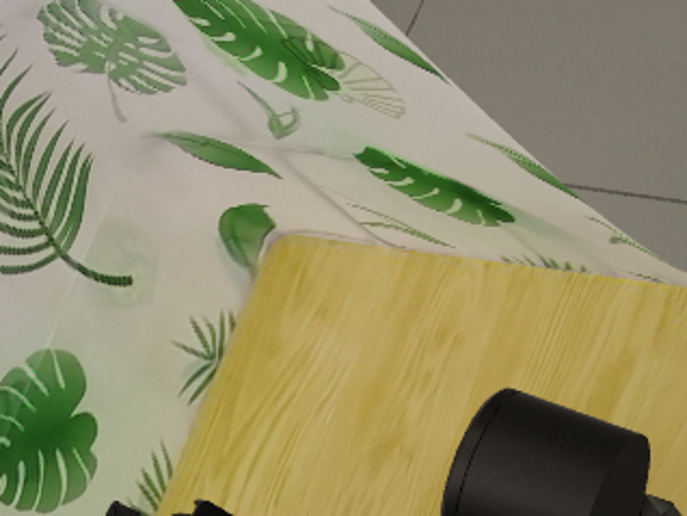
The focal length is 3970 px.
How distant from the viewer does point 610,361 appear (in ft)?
10.96

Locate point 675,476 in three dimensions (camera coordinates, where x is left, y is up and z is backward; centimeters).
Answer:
(-27.0, -17.8, -323.7)

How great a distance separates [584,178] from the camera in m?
4.52

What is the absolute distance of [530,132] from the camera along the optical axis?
15.114 ft

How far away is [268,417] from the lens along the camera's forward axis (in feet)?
11.63

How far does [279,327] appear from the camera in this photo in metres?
3.59

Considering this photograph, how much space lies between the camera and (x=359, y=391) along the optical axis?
3.49m

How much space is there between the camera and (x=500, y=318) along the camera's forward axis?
343.8cm

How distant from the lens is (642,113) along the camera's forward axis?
4.52 meters

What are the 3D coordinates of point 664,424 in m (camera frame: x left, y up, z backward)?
(-0.264, -0.137, -3.271)

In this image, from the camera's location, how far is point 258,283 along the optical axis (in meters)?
3.64

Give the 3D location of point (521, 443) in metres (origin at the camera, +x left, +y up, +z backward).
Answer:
(-0.119, -0.124, -2.656)
